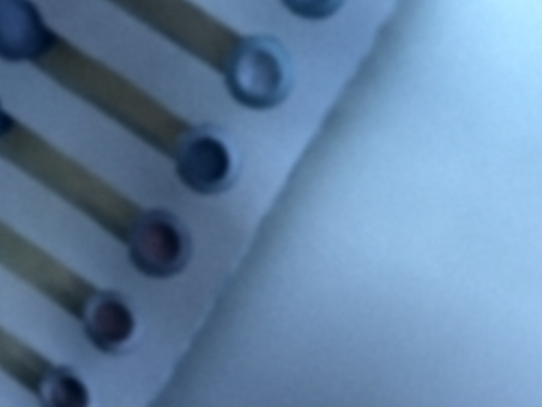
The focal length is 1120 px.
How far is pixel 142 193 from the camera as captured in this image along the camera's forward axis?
17.4 cm

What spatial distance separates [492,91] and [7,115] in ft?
0.250

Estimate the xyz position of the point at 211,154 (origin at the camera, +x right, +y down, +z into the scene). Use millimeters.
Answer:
(-9, -7, 169)

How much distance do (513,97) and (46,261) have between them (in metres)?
0.081

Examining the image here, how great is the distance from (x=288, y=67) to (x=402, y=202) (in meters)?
0.027

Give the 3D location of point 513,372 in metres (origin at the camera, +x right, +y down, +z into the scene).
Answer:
(0.036, 0.025, 0.169)

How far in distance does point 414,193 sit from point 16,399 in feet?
0.245

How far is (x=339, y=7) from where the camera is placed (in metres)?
0.158

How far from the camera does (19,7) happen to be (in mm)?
173

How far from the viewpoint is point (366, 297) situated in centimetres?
17.4

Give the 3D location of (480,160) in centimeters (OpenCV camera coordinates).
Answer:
(3.1, -0.6, 16.3)

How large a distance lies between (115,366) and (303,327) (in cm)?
3.1

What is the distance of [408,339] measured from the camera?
0.173 meters

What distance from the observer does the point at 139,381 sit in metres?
0.182

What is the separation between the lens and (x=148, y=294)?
178 mm

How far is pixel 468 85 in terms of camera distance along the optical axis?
0.161 meters

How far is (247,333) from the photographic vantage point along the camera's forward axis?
181mm
